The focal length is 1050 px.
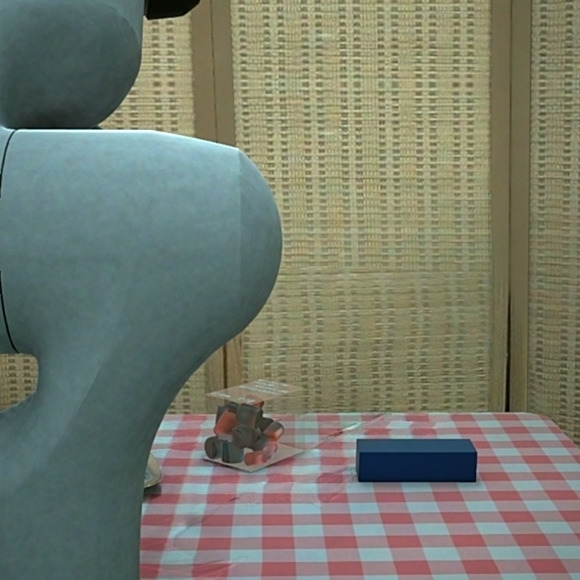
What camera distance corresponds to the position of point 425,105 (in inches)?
66.20

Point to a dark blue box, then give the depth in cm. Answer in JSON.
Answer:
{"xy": [373, 455], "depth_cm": 115.7}

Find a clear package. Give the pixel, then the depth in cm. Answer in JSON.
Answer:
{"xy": [258, 438], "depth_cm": 120.2}

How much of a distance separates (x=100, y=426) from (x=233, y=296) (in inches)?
3.39

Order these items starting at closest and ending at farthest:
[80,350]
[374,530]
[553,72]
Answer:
[80,350] → [374,530] → [553,72]

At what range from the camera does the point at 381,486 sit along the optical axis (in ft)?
3.77

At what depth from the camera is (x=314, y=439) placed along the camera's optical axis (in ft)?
4.33

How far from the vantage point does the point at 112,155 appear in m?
0.49

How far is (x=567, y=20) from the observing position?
1623 mm

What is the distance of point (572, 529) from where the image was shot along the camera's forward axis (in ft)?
3.38

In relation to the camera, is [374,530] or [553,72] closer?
[374,530]

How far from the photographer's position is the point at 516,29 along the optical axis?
65.27 inches

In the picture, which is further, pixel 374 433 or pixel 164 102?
pixel 164 102

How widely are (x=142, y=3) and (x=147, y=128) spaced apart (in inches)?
42.81

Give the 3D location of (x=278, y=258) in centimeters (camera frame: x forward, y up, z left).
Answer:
(51.5, 1.5, 0.6)

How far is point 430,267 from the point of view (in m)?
1.72

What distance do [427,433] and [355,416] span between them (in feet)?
0.39

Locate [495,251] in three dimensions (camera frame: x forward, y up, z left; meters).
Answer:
(1.718, 0.062, -0.335)

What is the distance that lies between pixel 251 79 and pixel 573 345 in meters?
0.67
